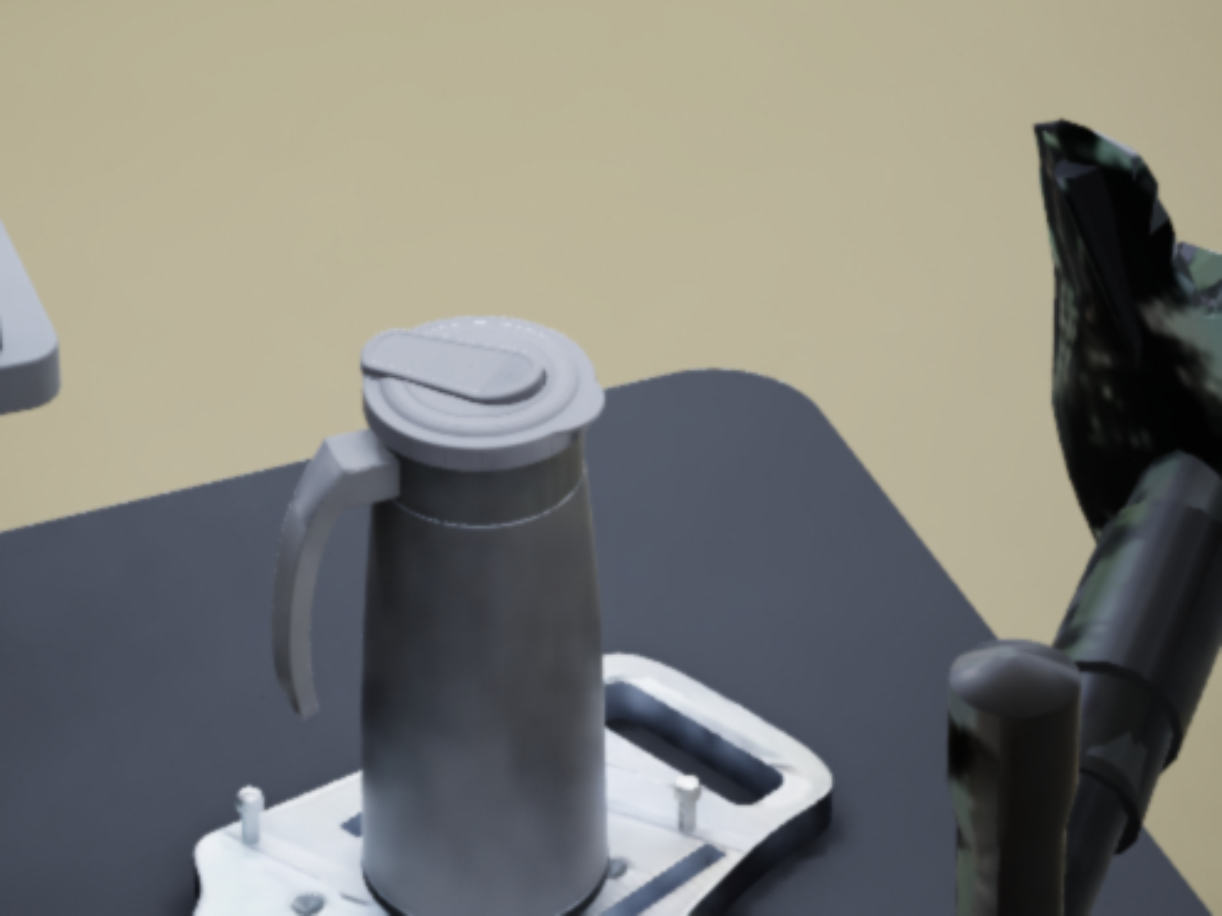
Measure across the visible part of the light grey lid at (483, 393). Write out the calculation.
Actual size ≈ 8.9 cm
Edge pixels: (362, 393), (604, 393)
Apparent size = 604 - 362 = 242 px
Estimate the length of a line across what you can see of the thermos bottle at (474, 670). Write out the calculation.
Actual size ≈ 12.4 cm
Edge pixels: (276, 677), (601, 667)
Apparent size = √((601 - 276)² + (677 - 667)²) = 325 px
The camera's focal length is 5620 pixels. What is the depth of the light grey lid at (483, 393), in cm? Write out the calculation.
Depth = focal length × actual size / apparent size = 5620 × 8.9 / 242 = 206.7 cm
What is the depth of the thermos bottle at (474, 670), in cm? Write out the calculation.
Depth = focal length × actual size / apparent size = 5620 × 12.4 / 325 = 214.4 cm
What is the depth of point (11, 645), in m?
2.379
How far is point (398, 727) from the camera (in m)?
2.138
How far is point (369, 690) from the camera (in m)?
2.150
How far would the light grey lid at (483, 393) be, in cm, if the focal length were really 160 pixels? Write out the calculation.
Depth = focal length × actual size / apparent size = 160 × 8.9 / 242 = 5.9 cm
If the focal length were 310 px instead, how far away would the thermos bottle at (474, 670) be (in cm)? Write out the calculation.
Depth = focal length × actual size / apparent size = 310 × 12.4 / 325 = 11.8 cm
